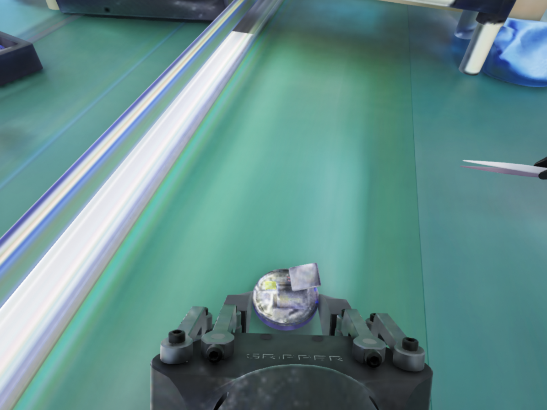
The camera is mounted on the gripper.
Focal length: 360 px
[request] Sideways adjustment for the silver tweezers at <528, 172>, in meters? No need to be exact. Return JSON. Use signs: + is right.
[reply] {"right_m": 0.20}
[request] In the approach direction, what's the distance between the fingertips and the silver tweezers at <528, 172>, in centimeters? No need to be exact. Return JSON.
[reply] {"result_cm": 6}
